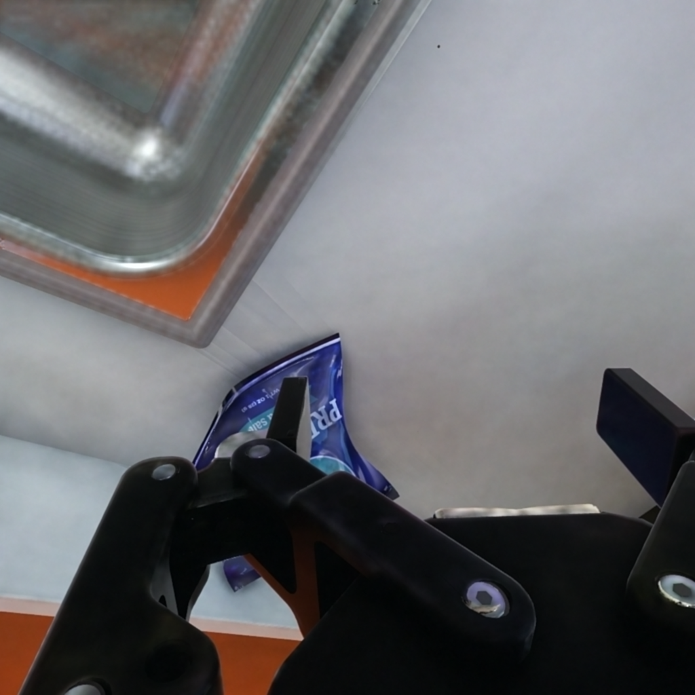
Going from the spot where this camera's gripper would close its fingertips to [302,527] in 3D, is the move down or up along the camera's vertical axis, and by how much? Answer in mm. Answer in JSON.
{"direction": "down", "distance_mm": 20}

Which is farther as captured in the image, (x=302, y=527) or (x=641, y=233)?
(x=641, y=233)

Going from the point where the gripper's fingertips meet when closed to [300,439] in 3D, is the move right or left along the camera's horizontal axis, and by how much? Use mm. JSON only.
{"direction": "left", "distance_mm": 42}

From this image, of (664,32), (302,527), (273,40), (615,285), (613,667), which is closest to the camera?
(613,667)

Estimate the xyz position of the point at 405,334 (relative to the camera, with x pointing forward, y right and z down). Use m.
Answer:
(0.360, 0.039, -0.009)

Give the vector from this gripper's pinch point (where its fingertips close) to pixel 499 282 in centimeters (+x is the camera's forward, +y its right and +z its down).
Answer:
(17.7, 6.7, -5.4)

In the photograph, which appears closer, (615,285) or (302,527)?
(302,527)

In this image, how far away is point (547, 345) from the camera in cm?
39.2

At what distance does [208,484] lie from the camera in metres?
0.109

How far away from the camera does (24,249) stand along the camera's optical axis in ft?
0.899

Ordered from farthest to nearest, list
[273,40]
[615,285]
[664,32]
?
1. [615,285]
2. [273,40]
3. [664,32]

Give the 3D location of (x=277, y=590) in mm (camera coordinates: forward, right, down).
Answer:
(106, -14, 48)

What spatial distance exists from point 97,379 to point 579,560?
1.046 feet

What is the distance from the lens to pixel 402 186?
29.2cm

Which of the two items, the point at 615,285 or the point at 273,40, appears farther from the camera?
the point at 615,285

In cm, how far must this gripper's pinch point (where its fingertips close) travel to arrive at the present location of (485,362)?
23.3

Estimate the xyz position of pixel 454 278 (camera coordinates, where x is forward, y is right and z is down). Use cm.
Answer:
(33.8, 6.8, -4.4)

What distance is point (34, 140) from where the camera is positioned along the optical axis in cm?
32.1

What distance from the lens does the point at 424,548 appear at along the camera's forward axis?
0.253 feet

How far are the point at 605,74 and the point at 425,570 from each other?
29.1 cm

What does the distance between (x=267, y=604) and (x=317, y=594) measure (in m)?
0.317

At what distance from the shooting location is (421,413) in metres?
0.414

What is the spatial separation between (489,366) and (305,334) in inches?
5.64

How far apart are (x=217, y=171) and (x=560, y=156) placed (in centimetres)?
19.4

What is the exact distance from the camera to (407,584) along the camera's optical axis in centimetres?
7.2

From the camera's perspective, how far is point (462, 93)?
267mm

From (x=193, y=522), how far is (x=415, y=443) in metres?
0.345
